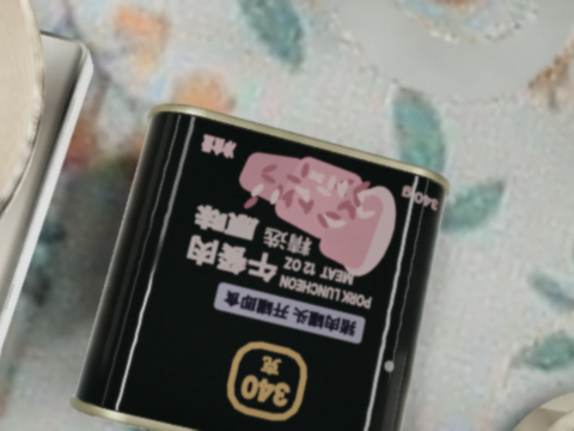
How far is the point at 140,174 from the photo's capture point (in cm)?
20.0

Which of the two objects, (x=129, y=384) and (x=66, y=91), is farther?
(x=66, y=91)

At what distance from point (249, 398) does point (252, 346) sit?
0.01m

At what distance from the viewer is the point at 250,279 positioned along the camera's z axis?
0.631ft

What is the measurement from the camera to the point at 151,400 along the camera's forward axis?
0.601 feet

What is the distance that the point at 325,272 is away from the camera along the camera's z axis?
196 mm

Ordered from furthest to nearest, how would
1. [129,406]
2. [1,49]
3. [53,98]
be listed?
[53,98] → [1,49] → [129,406]

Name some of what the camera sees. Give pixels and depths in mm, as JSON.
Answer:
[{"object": "black rectangular tin", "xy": [333, 244], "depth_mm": 198}]

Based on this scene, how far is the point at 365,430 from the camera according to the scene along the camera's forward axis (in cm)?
19.1

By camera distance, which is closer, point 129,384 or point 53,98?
point 129,384

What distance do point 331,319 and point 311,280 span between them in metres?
0.01

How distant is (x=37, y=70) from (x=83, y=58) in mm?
64

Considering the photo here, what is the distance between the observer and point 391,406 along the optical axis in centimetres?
19.5

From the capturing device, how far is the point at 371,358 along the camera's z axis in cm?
19.4

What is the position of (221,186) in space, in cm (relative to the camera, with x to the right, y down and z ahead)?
(-1.7, -0.8, 19.5)

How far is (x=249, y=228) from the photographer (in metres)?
0.20

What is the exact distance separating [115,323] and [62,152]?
76mm

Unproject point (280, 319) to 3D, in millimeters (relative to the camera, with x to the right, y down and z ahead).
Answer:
(-2, 27, 192)
